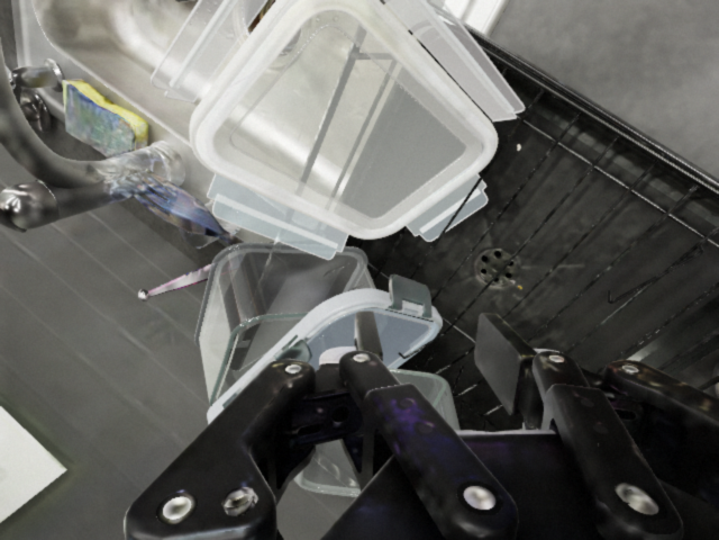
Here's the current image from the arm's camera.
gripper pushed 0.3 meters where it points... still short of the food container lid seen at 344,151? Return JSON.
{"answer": false}
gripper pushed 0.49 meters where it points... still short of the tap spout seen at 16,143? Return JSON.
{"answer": false}
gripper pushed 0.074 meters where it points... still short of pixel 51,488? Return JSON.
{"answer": true}
